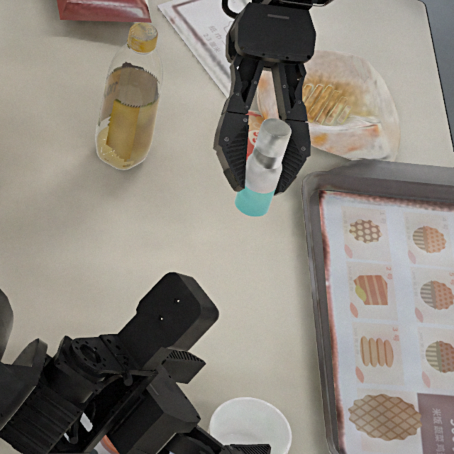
the fry at (323, 96) depth (from camera) (m): 1.82
the clear tea bottle at (130, 130) z-depth (m): 1.68
the clear tea bottle at (130, 130) breadth (m): 0.06
farther one between the small bottle at (254, 199) and the dark gray serving tray at (441, 181): dark gray serving tray
